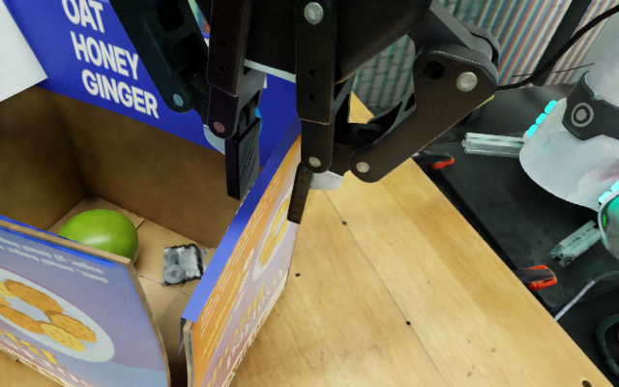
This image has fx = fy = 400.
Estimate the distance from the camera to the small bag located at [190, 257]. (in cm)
38.4

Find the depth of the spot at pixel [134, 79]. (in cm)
27.3

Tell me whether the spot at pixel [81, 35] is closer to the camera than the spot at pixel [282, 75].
no

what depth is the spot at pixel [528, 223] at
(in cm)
58.2

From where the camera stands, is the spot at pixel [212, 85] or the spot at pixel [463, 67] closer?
spot at pixel [463, 67]

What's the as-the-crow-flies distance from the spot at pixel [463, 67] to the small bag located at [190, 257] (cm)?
33.2

